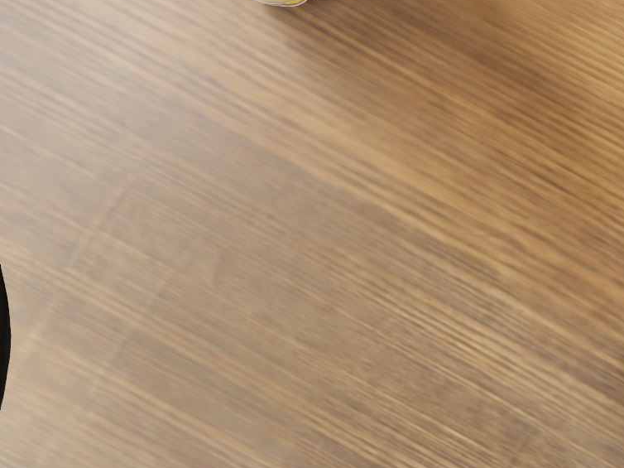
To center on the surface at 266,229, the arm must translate left.
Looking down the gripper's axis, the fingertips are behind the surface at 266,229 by nineteen centimetres.
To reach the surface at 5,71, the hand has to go left.
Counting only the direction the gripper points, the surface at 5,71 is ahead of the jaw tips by twenty-two centimetres.
